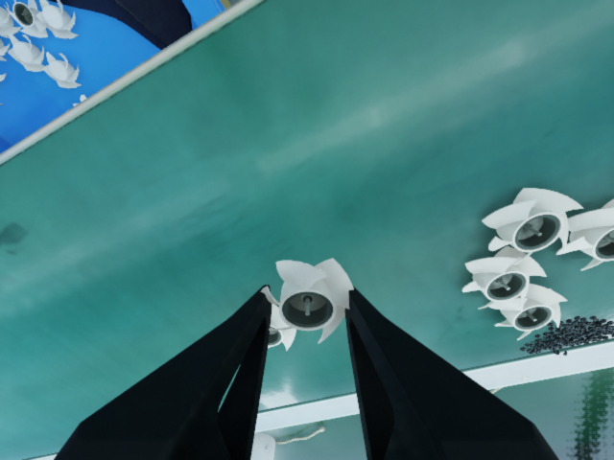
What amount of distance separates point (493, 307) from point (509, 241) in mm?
66

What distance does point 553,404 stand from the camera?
24.5cm

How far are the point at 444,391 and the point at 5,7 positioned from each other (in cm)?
58.5

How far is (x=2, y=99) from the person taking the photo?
36.6 cm

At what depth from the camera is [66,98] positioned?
36.3cm

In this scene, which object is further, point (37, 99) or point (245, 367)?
point (37, 99)

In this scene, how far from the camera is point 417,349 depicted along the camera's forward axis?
0.060 meters

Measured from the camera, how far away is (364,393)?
3.36 inches

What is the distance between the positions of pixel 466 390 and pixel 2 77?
2.065ft

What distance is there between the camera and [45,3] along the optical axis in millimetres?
303

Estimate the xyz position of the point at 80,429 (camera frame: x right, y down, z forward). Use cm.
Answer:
(-3.9, 3.4, 4.0)

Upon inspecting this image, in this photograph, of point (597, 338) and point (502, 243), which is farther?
point (597, 338)

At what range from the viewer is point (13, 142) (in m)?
0.397

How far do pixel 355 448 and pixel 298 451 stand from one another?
76mm

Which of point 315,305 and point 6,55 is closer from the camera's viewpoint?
point 315,305

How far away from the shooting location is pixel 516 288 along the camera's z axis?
0.149 metres

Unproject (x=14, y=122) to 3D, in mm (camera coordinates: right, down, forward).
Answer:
(-479, -177, 382)
